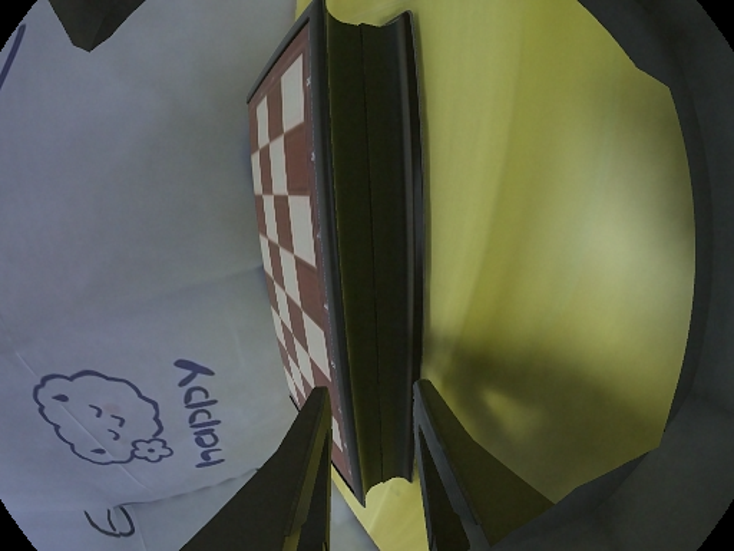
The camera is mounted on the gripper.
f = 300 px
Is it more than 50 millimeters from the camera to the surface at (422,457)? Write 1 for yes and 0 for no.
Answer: 1
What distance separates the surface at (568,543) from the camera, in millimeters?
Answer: Approximately 9 millimeters.
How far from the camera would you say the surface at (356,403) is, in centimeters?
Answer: I'd say 11.8 centimeters.
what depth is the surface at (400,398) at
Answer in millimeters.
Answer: Its depth is about 132 millimeters.
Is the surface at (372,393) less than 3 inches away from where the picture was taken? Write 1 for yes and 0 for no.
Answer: 0
